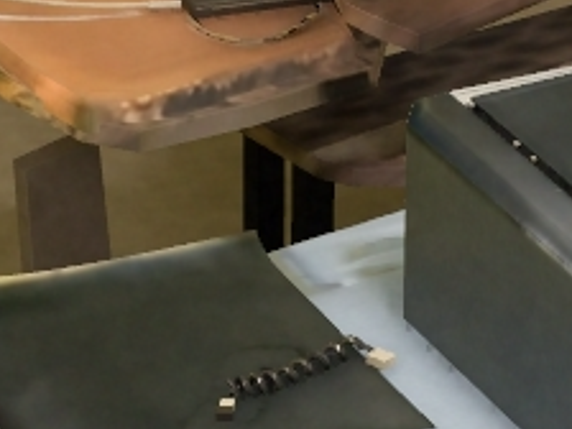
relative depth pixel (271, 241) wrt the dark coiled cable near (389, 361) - 1.51 metres
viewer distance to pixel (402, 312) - 3.82 metres
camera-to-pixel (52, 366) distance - 3.74 metres
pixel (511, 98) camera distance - 3.73 metres
